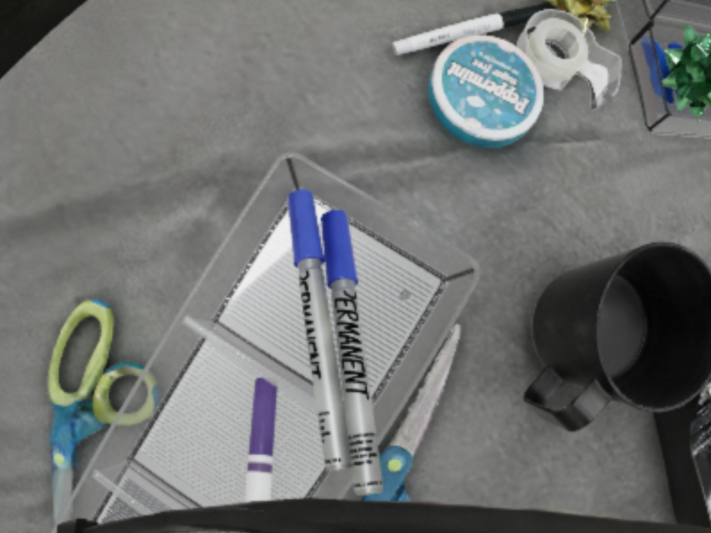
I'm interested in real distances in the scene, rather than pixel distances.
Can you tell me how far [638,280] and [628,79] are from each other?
169 millimetres

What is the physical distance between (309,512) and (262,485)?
0.718 ft

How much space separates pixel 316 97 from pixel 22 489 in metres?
0.36

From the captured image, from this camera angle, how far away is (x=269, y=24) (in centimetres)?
33.9

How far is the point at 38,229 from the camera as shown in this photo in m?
0.32

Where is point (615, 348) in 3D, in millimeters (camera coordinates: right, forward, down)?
(161, 286, 53)

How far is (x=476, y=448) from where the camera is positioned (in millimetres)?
313

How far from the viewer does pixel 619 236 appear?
1.079 feet

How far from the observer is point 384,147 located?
0.33 meters

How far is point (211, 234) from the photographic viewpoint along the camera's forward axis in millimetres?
322

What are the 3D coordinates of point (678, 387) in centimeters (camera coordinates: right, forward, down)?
(17.0, 22.9, 6.6)

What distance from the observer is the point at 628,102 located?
1.115 feet

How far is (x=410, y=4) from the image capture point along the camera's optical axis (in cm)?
34.1

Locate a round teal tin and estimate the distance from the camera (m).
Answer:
(483, 84), 0.316 m

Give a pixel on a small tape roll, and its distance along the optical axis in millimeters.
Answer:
(547, 27), 320 millimeters

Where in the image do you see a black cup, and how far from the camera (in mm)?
(622,336), 287 mm

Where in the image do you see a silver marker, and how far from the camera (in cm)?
(332, 382), 26.2 cm

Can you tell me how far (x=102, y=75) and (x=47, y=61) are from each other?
6.0 cm
